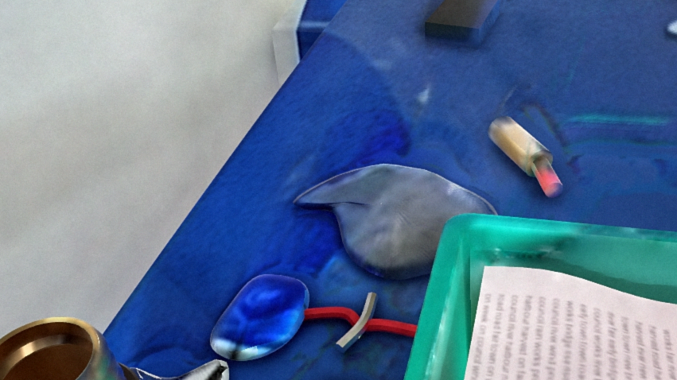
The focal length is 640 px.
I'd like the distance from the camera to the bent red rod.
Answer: Looks like 20.5 inches.
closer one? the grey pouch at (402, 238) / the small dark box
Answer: The grey pouch, it seems.
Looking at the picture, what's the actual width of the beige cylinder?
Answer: Around 1.3 inches across.
